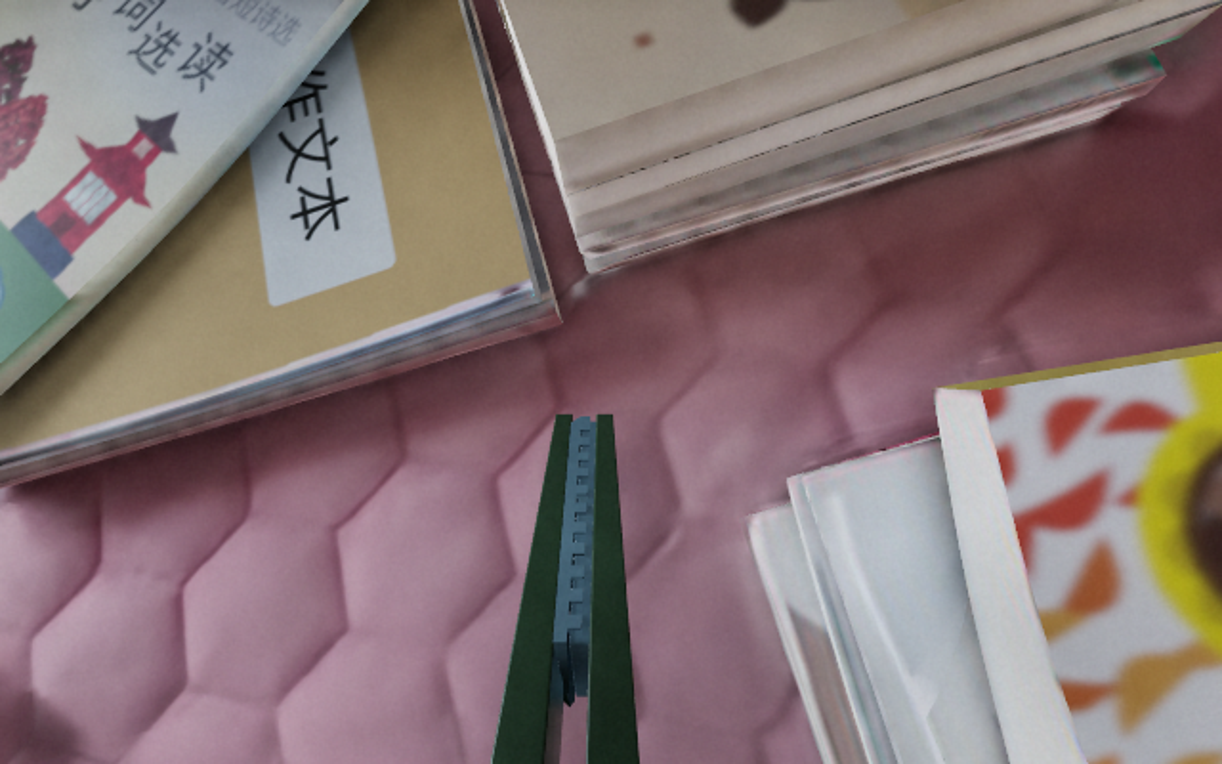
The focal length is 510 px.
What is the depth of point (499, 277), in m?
0.184
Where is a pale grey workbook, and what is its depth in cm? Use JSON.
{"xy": [957, 730], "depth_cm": 14.9}
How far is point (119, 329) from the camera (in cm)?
20.1
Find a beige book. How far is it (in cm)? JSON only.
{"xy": [627, 184], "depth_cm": 15.5}
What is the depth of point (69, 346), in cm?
20.2
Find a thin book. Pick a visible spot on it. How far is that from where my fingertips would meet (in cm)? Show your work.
Where the fingertips would meet: at (585, 455), depth ~ 11.6 cm
Thin book: at (791, 615), depth ~ 17.3 cm
Ahead = object depth - fingertip depth = 17.3 - 11.6 = 5.7 cm
Right of the fingertips ~ 6.7 cm
Down from the fingertips ~ 6.3 cm
Distance = sqrt(ahead**2 + right**2 + down**2) = sqrt(5.7**2 + 6.7**2 + 6.3**2) = 10.8 cm
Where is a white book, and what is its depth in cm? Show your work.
Location: (888, 591)
Opposite edges: (852, 624), (967, 591)
Size in the image = sqrt((967 - 852)**2 + (624 - 591)**2) = 120 px
Physical size ~ 3.7 cm
Distance from the camera = focal length * physical size / size in the image = 510 * 3.7 / 120 = 15.7 cm
